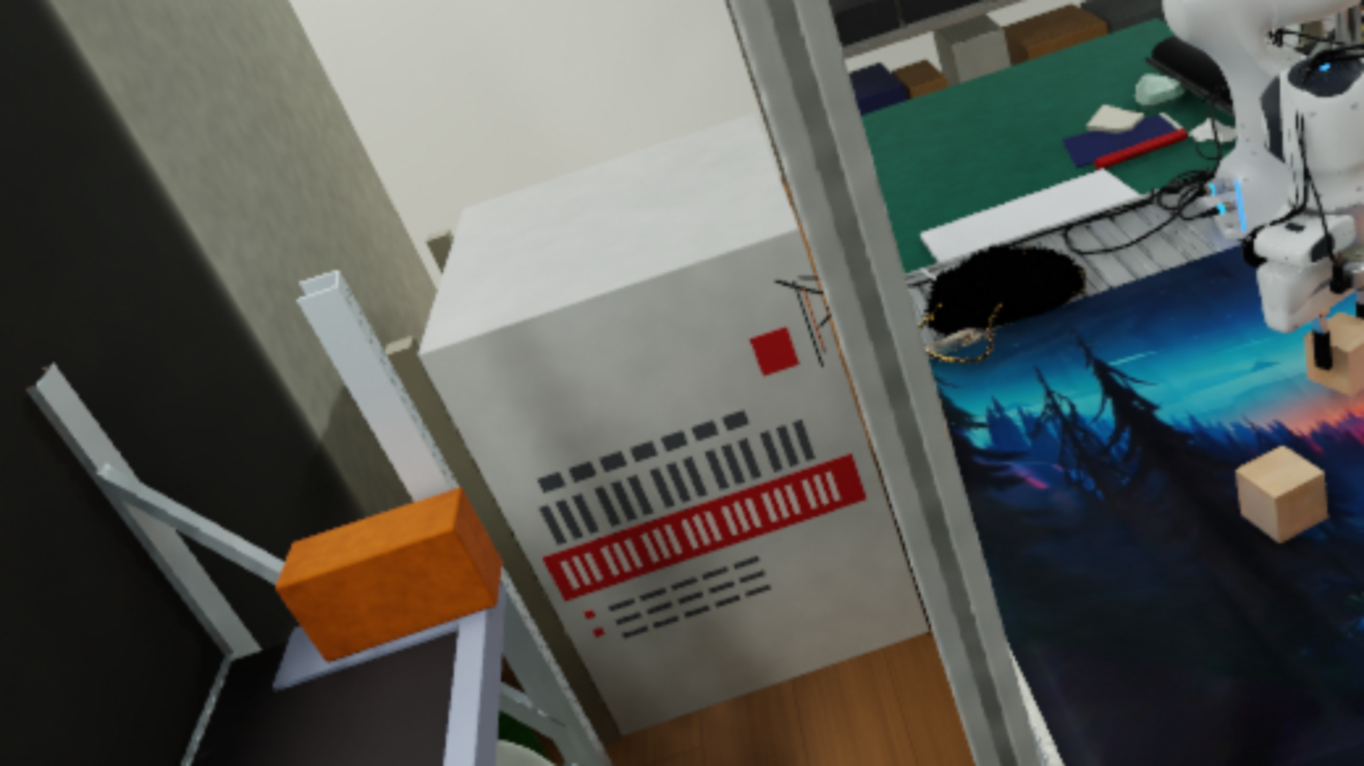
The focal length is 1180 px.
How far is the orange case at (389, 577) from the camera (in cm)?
152.3
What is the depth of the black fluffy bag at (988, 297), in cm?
165.5
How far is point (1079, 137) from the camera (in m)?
2.235
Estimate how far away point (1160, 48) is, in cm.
235.1
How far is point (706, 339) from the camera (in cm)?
193.2
